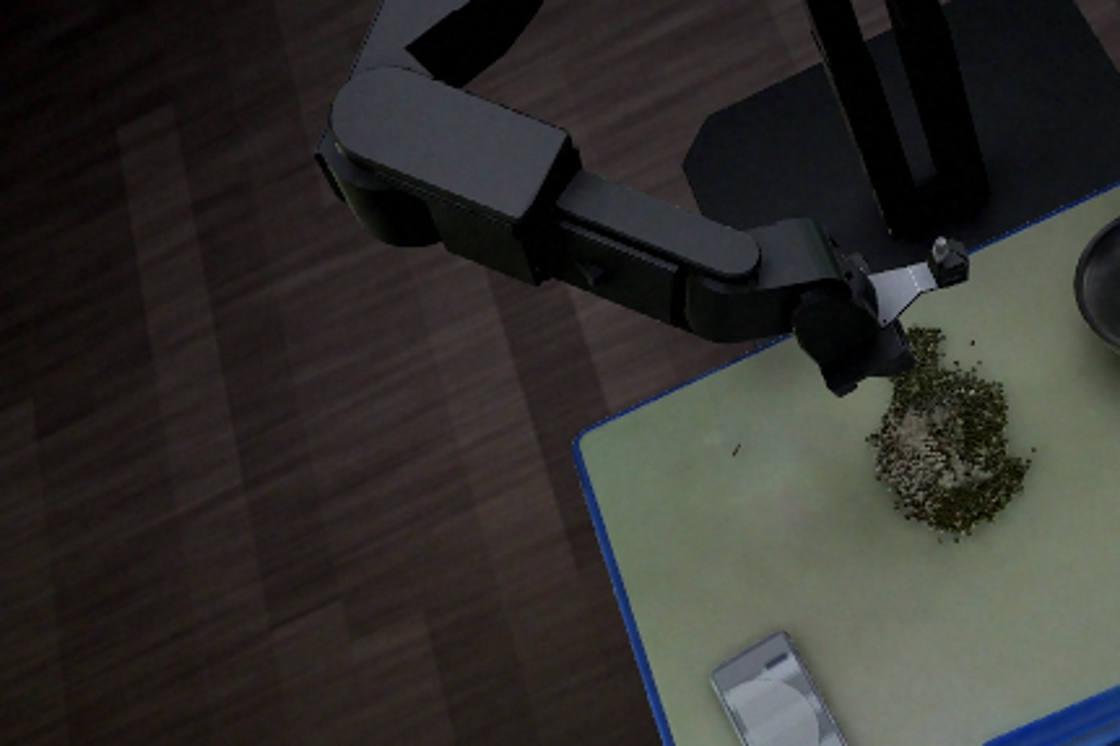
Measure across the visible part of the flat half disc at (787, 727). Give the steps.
Actual size ≈ 5.6 cm
Opposite edges: (754, 744), (815, 713)
Size in pixels = √((815 − 754)² + (744 − 713)²) = 68 px
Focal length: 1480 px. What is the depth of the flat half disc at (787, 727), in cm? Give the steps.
Distance from the camera = focal length × actual size ÷ size in pixels = 1480 × 5.6 ÷ 68 = 121.9 cm
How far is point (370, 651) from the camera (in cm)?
226.9
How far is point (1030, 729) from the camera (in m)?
1.15
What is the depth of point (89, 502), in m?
2.54
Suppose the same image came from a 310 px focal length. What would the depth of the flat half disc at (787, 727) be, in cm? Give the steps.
Distance from the camera = focal length × actual size ÷ size in pixels = 310 × 5.6 ÷ 68 = 25.5 cm
